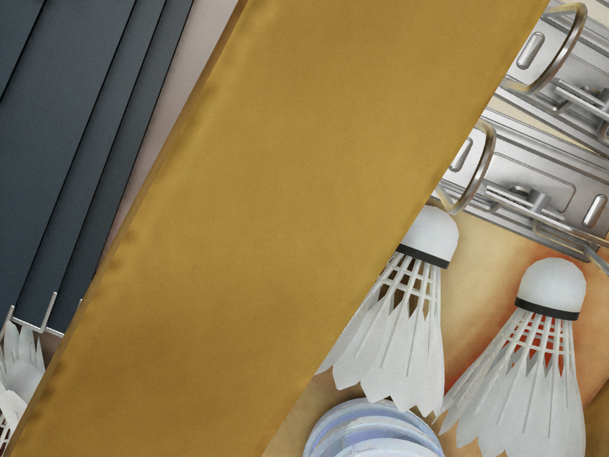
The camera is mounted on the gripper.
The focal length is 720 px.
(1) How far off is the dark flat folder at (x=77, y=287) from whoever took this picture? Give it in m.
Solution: It's 0.328 meters away.
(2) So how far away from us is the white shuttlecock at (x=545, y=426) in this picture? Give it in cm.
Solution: Estimated at 28.1 centimeters.
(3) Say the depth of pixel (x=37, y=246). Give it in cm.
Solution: Depth: 31.8 centimeters.
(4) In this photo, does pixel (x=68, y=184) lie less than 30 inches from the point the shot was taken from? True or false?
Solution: true
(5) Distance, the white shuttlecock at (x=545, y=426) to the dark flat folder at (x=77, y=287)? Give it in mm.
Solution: About 209 millimeters.
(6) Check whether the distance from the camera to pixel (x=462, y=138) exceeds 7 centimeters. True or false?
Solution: true
